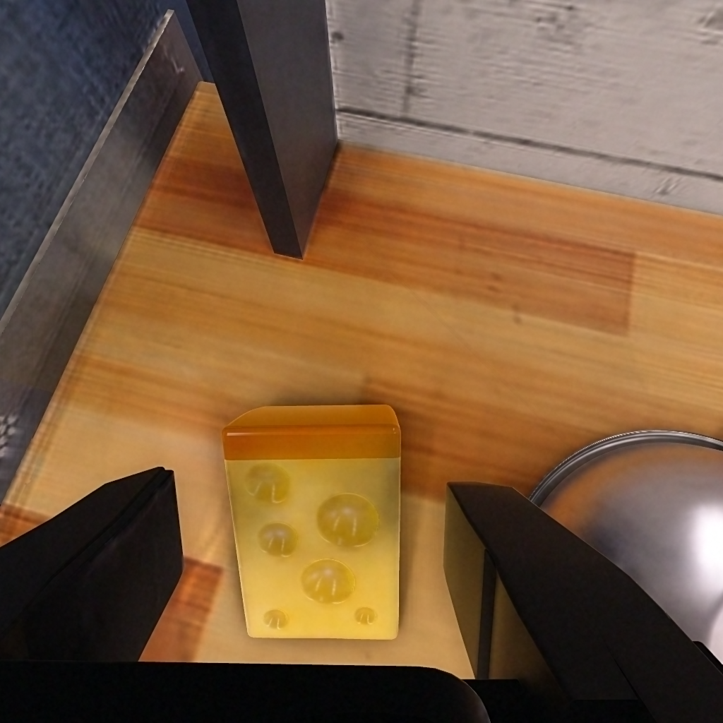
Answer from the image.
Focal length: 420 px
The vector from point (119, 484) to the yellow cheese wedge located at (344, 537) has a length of 4.8cm.
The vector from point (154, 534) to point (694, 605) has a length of 10.0cm.
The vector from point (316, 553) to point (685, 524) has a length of 7.8cm.
